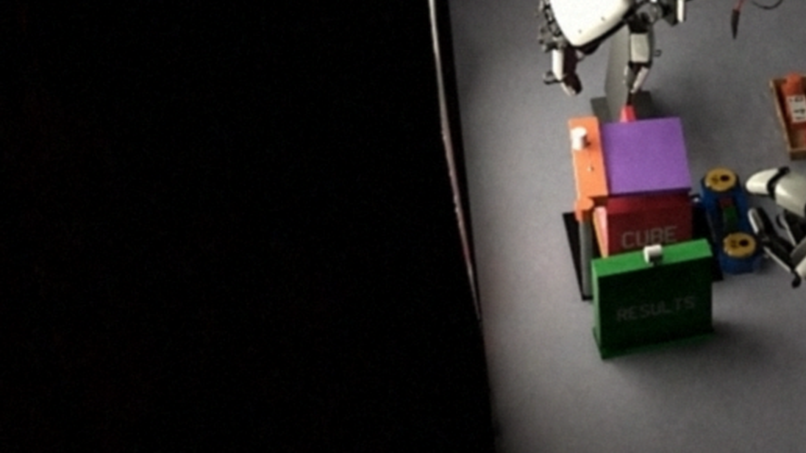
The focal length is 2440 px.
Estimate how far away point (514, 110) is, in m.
3.141
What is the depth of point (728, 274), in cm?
292.1
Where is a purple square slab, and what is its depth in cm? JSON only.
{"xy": [631, 163], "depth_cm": 285.0}
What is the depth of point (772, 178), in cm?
271.3
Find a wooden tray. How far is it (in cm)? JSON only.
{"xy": [797, 138], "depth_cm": 308.1}
